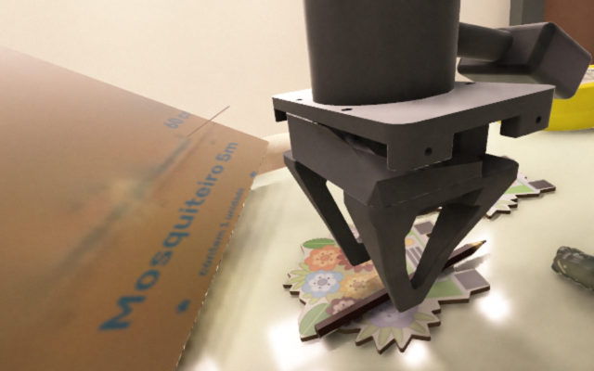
Q: Find the distance between the dark brown pencil located at (341,315) and the camera.
A: 16.3 centimetres
Q: What's the depth of point (280,360) in this frame?
A: 15.9 centimetres
Q: Tell me if point (585,216) is beyond 10 centimetres from the camera. Reply YES or NO.
A: YES
Q: For the log: distance between the dark brown pencil located at (341,315) and point (585,216)?
A: 17.6 centimetres
Q: Quick one: depth of point (329,149)?
A: 12.2 centimetres
Q: What's the camera's distance to point (380,177)?
A: 9.6 centimetres
Q: Determine whether point (491,354) or point (207,327) is closer to the camera.
A: Point (491,354)
